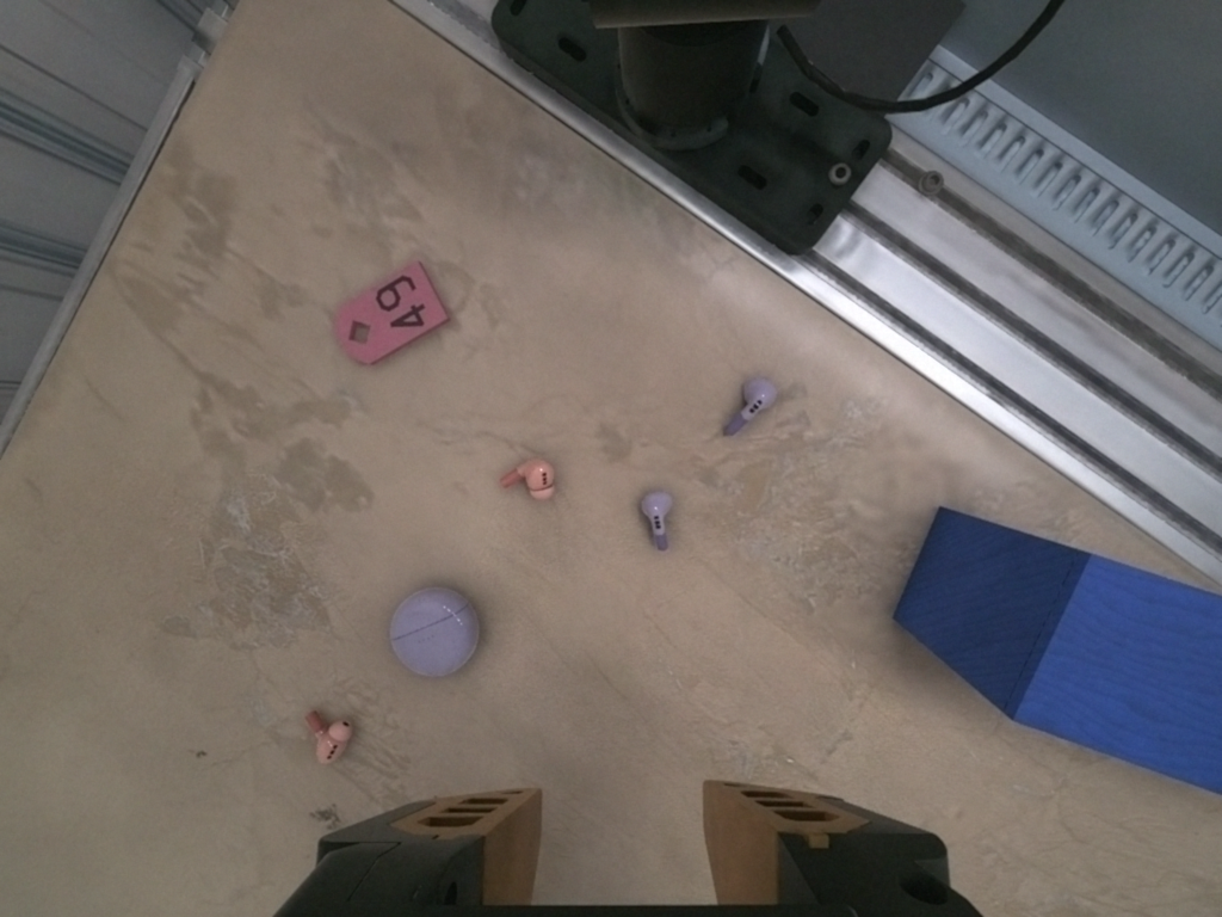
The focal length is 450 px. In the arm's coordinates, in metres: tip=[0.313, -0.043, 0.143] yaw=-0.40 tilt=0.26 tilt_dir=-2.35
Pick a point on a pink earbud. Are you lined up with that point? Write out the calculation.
Pink earbud: pixel (538, 472)
Spot straight below the gripper: (638, 606)
Offset right in the picture ≈ -0.053 m
Offset up in the picture ≈ 0.080 m
Picture right, in the arm's axes = (cos(yaw), sin(yaw)) = (cos(-0.40), sin(-0.40)) = (0.921, -0.389)
Picture up, in the arm's axes = (-sin(yaw), cos(yaw)) = (0.389, 0.921)
Move = offset right × picture right + offset up × picture up = -0.053 × (0.921, -0.389) + 0.080 × (0.389, 0.921) = (-0.018, 0.094) m
New position = tip + move = (0.313, -0.043) + (-0.018, 0.094) = (0.295, 0.051) m
Distance to move = √((-0.018)² + 0.094²) = 0.096 m
Lined up (within 0.02 m)? 0.096 ≥ 0.02, so no
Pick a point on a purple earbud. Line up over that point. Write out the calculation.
Purple earbud: pixel (757, 391)
Spot straight below the gripper: (638, 606)
Offset right in the picture ≈ 0.060 m
Offset up in the picture ≈ 0.123 m
Picture right, in the arm's axes = (cos(yaw), sin(yaw)) = (cos(-0.40), sin(-0.40)) = (0.921, -0.389)
Picture up, in the arm's axes = (-sin(yaw), cos(yaw)) = (0.389, 0.921)
Move = offset right × picture right + offset up × picture up = 0.060 × (0.921, -0.389) + 0.123 × (0.389, 0.921) = (0.103, 0.090) m
New position = tip + move = (0.313, -0.043) + (0.103, 0.090) = (0.416, 0.047) m
Distance to move = √(0.103² + 0.090²) = 0.137 m
Lined up already (within 0.02 m)? 0.137 ≥ 0.02, so no
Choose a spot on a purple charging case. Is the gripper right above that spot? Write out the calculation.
Purple charging case: pixel (426, 622)
Spot straight below the gripper: (638, 606)
Offset right in the picture ≈ -0.117 m
Offset up in the picture ≈ -0.005 m
Picture right, in the arm's axes = (cos(yaw), sin(yaw)) = (cos(-0.40), sin(-0.40)) = (0.921, -0.389)
Picture up, in the arm's axes = (-sin(yaw), cos(yaw)) = (0.389, 0.921)
Move = offset right × picture right + offset up × picture up = -0.117 × (0.921, -0.389) + (-0.005) × (0.389, 0.921) = (-0.110, 0.041) m
New position = tip + move = (0.313, -0.043) + (-0.110, 0.041) = (0.203, -0.002) m
Distance to move = √((-0.110)² + 0.041²) = 0.117 m
Lined up (within 0.02 m)? 0.117 ≥ 0.02, so no
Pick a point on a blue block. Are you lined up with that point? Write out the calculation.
Blue block: pixel (1156, 689)
Spot straight below the gripper: (638, 606)
Offset right in the picture ≈ 0.182 m
Offset up in the picture ≈ 0.015 m (measured in the arm's xy plane; from this camera angle, the point appears below the landing spot)
Picture right, in the arm's axes = (cos(yaw), sin(yaw)) = (cos(-0.40), sin(-0.40)) = (0.921, -0.389)
Picture up, in the arm's axes = (-sin(yaw), cos(yaw)) = (0.389, 0.921)
Move = offset right × picture right + offset up × picture up = 0.182 × (0.921, -0.389) + 0.015 × (0.389, 0.921) = (0.173, -0.057) m
New position = tip + move = (0.313, -0.043) + (0.173, -0.057) = (0.486, -0.100) m
Distance to move = √(0.173² + (-0.057)²) = 0.182 m
Lined up (within 0.02 m)? 0.182 ≥ 0.02, so no
